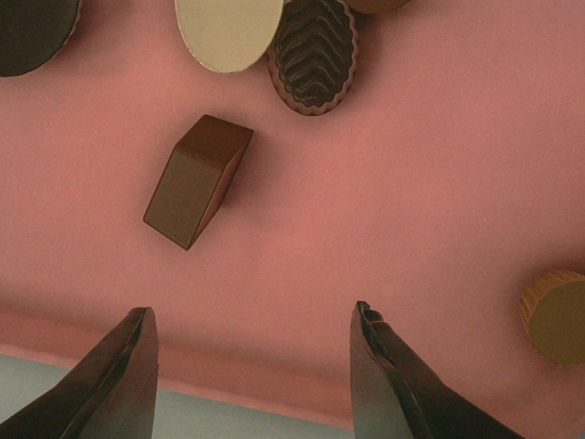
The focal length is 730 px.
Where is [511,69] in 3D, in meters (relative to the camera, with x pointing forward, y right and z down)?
(0.209, 0.062, -0.043)

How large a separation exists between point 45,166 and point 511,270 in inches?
5.55

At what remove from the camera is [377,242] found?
0.218m

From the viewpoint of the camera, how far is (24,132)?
21.2 centimetres

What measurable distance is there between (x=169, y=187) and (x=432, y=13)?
0.088 m

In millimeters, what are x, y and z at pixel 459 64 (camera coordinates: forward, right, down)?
(209, 47, -44)

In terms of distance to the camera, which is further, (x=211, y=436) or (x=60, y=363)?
(x=211, y=436)

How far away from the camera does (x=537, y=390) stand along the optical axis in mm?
224

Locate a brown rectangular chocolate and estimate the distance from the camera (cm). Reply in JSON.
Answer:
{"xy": [185, 219], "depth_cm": 19.4}

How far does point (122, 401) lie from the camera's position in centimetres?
11.2

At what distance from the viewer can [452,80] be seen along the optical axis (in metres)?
0.210

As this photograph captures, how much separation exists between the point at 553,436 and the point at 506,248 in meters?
0.056

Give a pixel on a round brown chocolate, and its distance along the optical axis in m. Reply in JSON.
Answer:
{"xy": [557, 314], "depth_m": 0.203}

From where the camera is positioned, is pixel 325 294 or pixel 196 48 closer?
pixel 196 48

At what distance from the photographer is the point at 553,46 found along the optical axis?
20.8 cm

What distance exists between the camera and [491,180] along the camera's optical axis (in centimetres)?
21.5

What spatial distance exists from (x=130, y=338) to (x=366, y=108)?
0.367 feet

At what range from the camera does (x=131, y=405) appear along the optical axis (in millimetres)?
121
